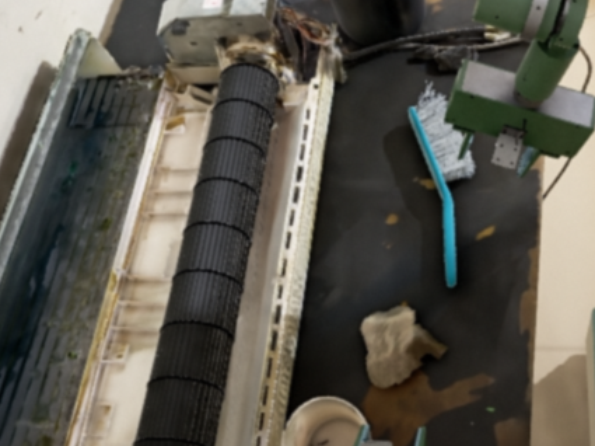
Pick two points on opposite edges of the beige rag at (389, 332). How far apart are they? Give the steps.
Real size ≈ 9.5 cm
Edge pixels: (376, 312), (413, 370)
Size in pixels = √((413 − 376)² + (370 − 312)²) = 69 px
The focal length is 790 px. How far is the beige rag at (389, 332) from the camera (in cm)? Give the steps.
Distance = focal length × real size / size in pixels = 790 × 9.5 / 69 = 108.8 cm
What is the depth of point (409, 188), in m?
1.189
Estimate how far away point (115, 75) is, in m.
1.333
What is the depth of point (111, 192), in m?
1.215
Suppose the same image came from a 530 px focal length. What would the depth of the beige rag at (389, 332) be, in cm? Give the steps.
Distance = focal length × real size / size in pixels = 530 × 9.5 / 69 = 73.0 cm
